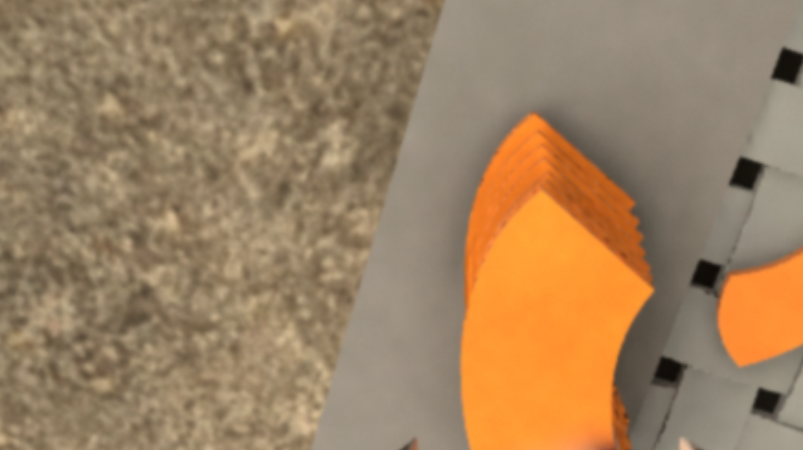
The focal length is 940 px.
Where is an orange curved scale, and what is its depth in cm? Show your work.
Pixel: (555, 298)
Edge pixels: (461, 375), (611, 382)
Apparent span = √((611 − 461)² + (382 − 375)²) = 150 px
True span ≈ 4.0 cm
Depth = focal length × true span / apparent span = 940 × 4.0 / 150 = 25.1 cm
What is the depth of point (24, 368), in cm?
71.5
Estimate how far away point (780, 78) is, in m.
0.278
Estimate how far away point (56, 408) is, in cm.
72.2
